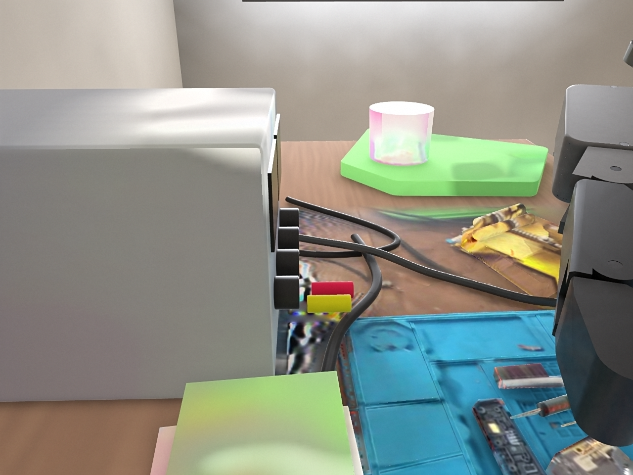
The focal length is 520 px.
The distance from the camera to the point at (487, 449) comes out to 0.266 metres.
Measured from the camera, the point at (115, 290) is 0.267 metres away.
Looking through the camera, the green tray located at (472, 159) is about 0.663 metres away.
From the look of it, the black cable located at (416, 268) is 0.429 metres from the camera.
